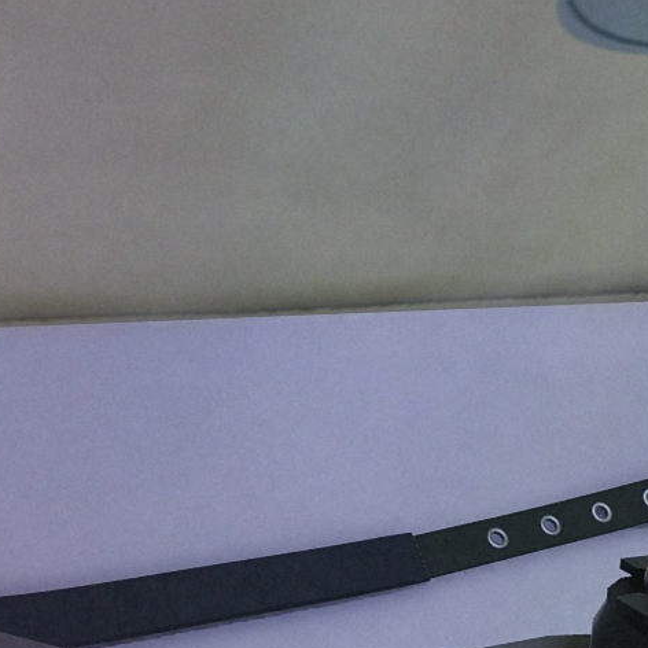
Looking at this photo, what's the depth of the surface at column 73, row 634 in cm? 28.2cm, roughly.
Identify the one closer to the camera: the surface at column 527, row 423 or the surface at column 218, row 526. Going with the surface at column 218, row 526.
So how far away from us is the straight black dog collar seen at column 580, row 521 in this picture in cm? Roughly 35.9cm.
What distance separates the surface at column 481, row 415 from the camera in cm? The camera is 38.9cm from the surface at column 481, row 415.
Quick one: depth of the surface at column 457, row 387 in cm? 39.7cm from the camera.
